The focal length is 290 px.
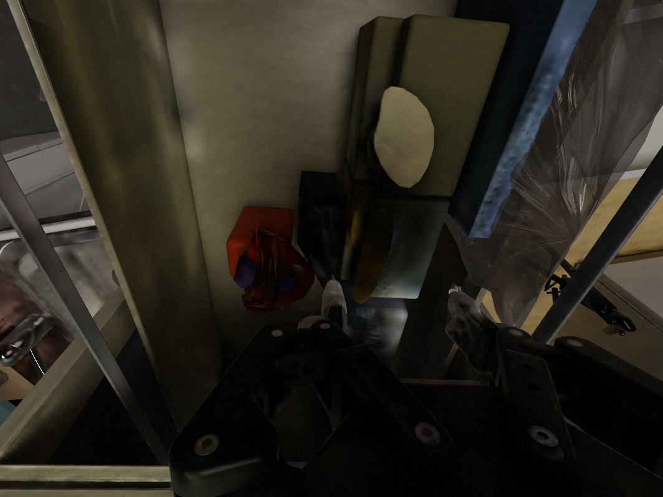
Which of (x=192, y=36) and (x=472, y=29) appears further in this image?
(x=192, y=36)

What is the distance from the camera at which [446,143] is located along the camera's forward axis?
0.243 m

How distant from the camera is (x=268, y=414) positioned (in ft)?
0.310

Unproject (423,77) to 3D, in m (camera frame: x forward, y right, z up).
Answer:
(0.217, 0.067, 0.125)

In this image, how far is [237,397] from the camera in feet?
0.254

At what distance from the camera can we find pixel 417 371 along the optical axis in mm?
408

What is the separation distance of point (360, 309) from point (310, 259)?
0.091 metres

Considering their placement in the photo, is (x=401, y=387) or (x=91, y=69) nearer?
(x=401, y=387)

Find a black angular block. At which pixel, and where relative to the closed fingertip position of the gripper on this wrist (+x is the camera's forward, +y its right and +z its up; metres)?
(313, 242), offset (0.132, -0.054, 0.033)

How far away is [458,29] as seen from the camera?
7.94 inches

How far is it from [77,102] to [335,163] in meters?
0.254

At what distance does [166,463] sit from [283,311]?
253 mm

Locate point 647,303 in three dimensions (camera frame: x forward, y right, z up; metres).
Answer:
(0.521, 0.544, -0.095)

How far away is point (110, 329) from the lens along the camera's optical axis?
258 millimetres

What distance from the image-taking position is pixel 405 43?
8.17 inches

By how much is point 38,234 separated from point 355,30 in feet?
1.044

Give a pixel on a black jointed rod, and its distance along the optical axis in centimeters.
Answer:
(605, 305), 44.1 centimeters

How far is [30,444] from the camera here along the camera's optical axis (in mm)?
184

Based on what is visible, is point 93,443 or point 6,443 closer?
point 6,443
